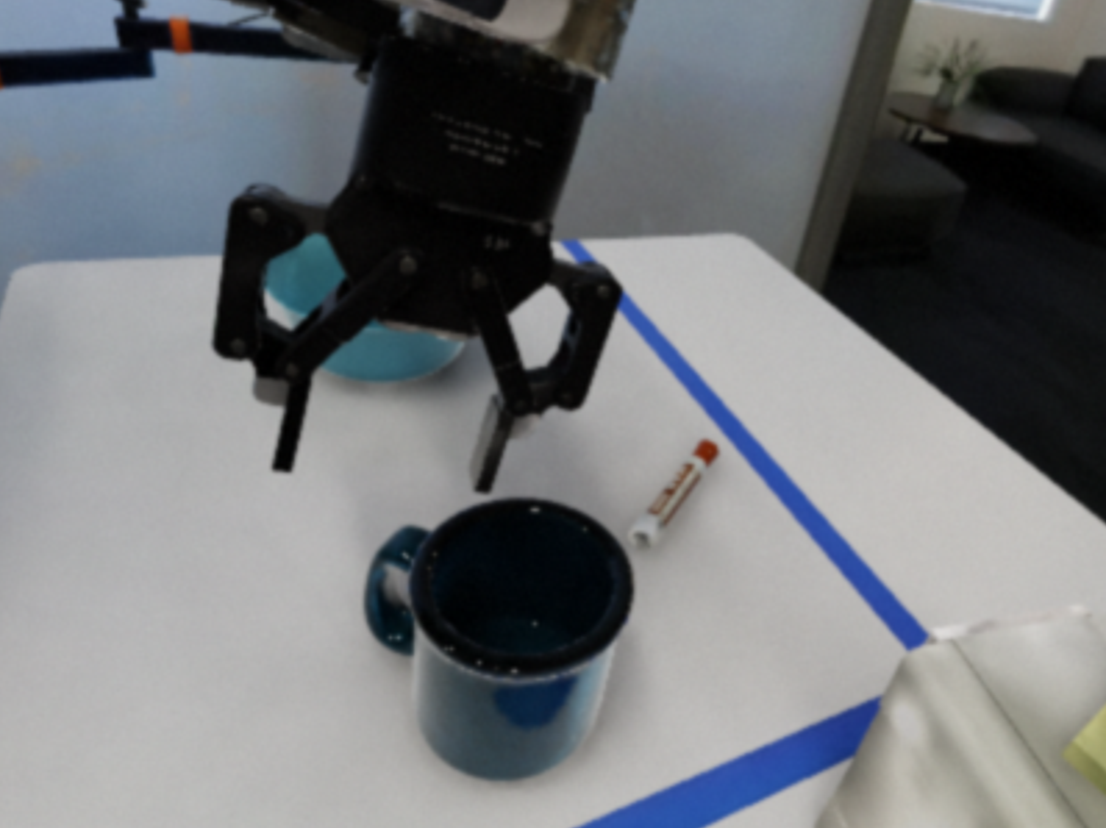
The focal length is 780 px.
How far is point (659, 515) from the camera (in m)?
0.52
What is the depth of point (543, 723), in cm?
34.8
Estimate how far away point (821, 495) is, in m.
0.60
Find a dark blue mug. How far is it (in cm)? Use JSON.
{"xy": [476, 648], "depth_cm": 32.4}
